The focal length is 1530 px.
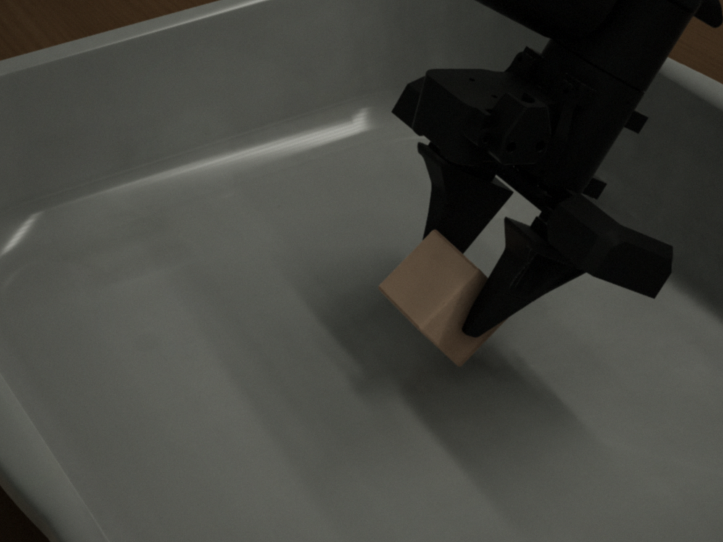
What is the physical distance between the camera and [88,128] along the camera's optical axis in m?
0.979

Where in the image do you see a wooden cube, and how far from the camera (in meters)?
(425, 288), 0.811 meters

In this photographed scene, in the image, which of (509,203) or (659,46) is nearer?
(659,46)

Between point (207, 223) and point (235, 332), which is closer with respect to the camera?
point (235, 332)

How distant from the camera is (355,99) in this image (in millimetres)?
1068

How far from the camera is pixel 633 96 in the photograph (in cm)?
78.0

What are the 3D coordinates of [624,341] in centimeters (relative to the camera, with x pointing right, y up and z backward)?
(14.9, -4.0, -86.6)

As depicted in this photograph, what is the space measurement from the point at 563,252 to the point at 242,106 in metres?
0.351

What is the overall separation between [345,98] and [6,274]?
27.2 cm

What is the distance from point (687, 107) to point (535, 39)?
0.484 feet

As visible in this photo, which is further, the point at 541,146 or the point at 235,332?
the point at 235,332

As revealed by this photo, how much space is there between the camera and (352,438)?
80.6 cm

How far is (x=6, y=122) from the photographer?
3.124 feet

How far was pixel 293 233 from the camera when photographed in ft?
3.169

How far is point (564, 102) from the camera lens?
76.3cm

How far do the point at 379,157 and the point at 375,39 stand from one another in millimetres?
87

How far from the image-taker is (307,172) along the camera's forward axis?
1.026 meters

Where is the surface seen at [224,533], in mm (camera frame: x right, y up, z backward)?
(-68, -130, -752)
